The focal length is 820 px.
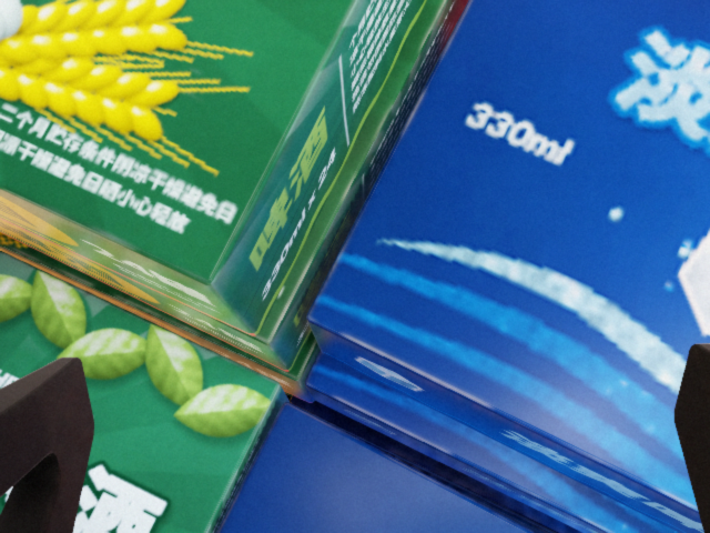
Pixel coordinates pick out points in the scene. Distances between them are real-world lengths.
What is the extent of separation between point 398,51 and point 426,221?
0.092 metres

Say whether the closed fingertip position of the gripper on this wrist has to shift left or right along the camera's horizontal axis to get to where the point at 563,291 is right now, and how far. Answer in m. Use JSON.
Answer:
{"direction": "right", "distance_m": 0.102}

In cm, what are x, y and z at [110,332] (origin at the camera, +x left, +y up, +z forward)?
(15.7, -4.2, 52.5)

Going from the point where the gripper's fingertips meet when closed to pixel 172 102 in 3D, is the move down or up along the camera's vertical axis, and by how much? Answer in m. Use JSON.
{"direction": "up", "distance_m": 0.079}

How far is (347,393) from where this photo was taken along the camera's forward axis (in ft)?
1.715

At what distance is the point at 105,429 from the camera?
1.670 feet

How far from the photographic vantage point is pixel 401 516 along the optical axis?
19.65 inches

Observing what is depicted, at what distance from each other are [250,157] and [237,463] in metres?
0.260

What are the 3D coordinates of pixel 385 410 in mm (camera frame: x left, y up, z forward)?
(-19, -91, 520)

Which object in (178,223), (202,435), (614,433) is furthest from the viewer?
(202,435)

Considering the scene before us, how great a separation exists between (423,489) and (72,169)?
0.302 m

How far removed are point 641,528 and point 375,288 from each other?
0.768ft

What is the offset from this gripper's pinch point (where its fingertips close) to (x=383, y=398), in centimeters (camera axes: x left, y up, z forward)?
(-1.4, -6.6, 39.9)

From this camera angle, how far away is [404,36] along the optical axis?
0.433 meters

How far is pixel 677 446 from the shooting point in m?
0.400

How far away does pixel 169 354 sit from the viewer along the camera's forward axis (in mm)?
521

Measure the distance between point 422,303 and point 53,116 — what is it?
7.90 inches

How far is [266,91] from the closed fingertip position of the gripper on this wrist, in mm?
207

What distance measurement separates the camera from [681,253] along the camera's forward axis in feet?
1.387

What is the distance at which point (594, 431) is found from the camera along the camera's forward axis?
0.403 meters

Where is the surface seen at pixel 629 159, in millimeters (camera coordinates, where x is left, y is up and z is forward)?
(-146, 57, 436)

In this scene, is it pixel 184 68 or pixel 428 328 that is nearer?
pixel 184 68

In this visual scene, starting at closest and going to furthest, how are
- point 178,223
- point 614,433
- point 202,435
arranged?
point 178,223 → point 614,433 → point 202,435

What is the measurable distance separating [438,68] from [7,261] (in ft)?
1.005

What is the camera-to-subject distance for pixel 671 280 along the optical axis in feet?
1.376

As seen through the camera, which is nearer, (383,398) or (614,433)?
(614,433)

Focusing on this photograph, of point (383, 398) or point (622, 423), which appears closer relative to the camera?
point (622, 423)
